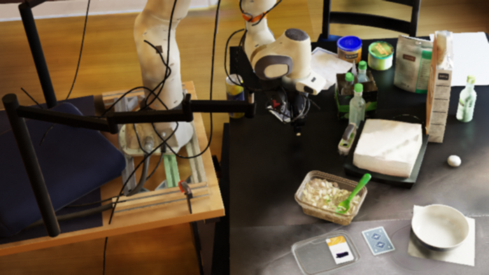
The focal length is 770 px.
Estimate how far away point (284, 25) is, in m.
4.204
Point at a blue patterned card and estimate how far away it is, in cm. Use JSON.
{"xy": [379, 238], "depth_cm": 212.6}
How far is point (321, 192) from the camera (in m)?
2.198
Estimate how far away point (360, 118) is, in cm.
242.4
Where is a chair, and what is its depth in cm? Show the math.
Position in the image: (382, 21)
Edge pixels: (322, 21), (418, 21)
Size in the image = 418 - 322 = 96 px
True size ~ 39.6 cm
Depth = focal length * true size / size in the image = 770 * 39.6 / 96 = 317.6 cm
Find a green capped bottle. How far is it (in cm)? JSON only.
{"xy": [471, 95], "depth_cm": 239.2}
